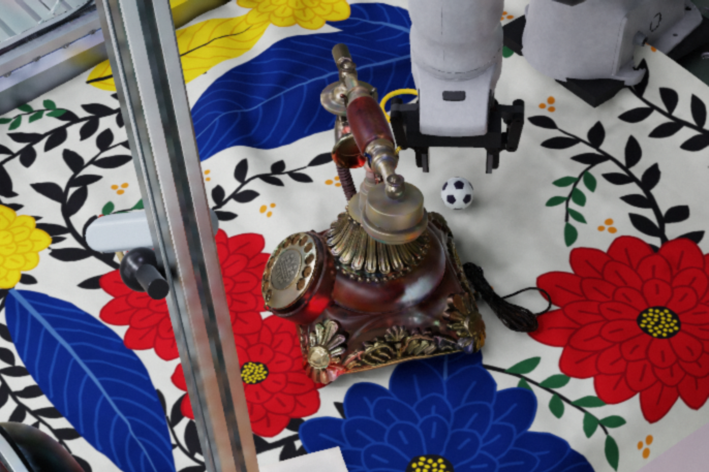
Could you tell me the width of the small soccer ball (metres)? Leave out the unit. Answer: 0.04
What distance separates the black bundled phone cable at pixel (524, 325) from the camera (metres)? Leave out the unit. Answer: 1.45
